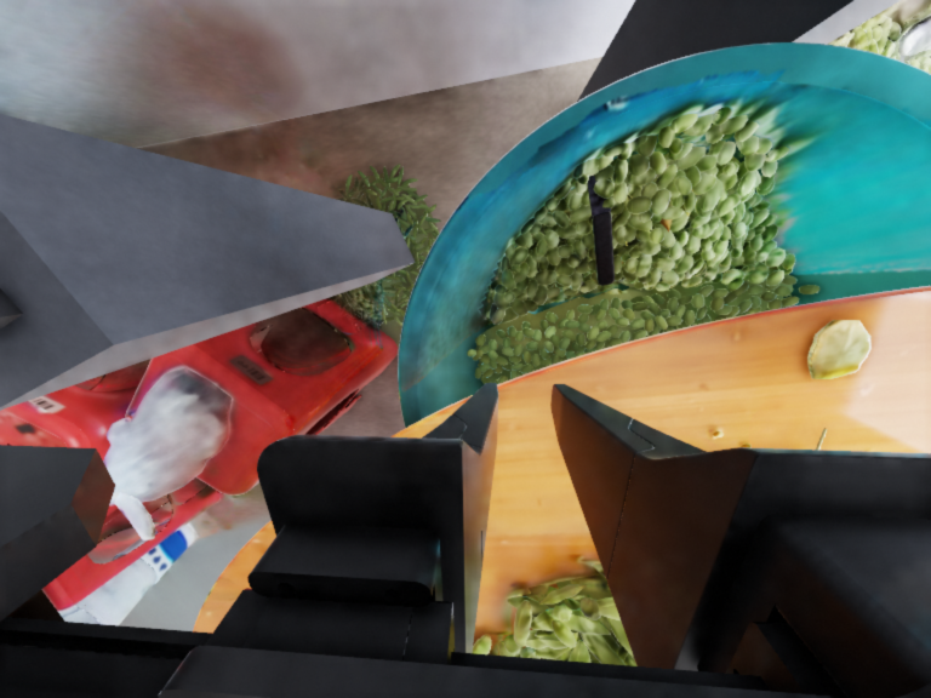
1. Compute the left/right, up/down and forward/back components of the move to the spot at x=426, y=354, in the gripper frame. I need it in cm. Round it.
6 to the left / 3 down / 12 forward
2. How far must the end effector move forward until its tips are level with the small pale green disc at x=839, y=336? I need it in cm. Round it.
4
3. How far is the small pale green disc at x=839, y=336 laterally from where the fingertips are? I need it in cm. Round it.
14 to the right
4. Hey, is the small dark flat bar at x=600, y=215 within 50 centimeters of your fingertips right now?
yep
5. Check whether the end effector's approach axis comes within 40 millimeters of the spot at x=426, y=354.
nope
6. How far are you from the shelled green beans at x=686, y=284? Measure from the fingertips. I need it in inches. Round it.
10
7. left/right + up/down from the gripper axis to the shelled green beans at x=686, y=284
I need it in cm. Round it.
17 to the right / 2 up
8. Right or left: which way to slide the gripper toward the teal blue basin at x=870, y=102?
right
